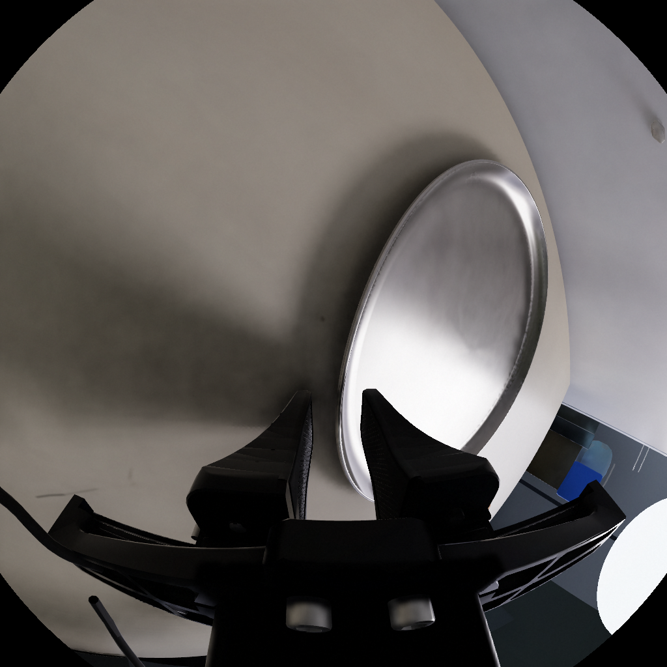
The surface at (337,339) or the surface at (198,366), farther from camera?
The surface at (337,339)
The surface at (363,31) or the surface at (528,405), farther from camera?
The surface at (528,405)
Say how far the surface at (363,131) is from the surface at (363,31).
6.0 centimetres
For this image, determine the depth of the surface at (282,135).
8.2 centimetres
What's the camera's distance to the surface at (292,319)?
10.8 centimetres
Could you estimate how far the surface at (363,131) is from the camera?
9.7 centimetres
In three-dimensional space, how far apart are the surface at (528,405) and the surface at (198,366)?
46.6 centimetres
Work out how far the surface at (337,339) is from the surface at (292,319).
2.4 centimetres
